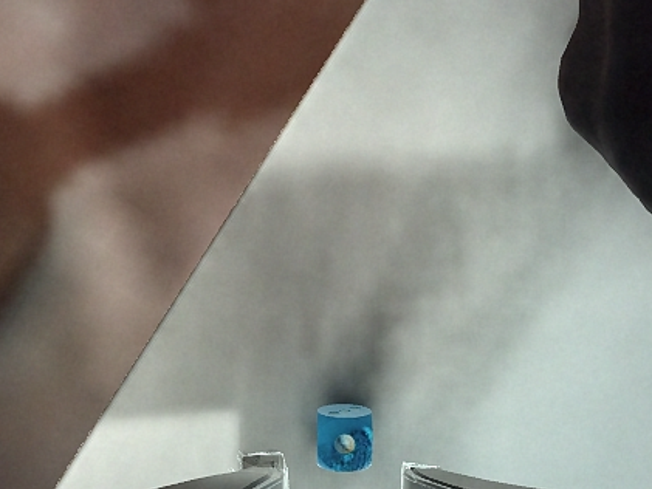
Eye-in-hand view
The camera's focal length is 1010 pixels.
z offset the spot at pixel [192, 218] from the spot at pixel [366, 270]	74.4cm
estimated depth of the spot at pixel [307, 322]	23.8cm
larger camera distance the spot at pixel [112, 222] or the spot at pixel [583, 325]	The spot at pixel [112, 222]
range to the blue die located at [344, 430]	22.7cm
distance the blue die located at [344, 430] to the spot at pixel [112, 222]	78.6cm
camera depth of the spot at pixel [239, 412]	23.9cm
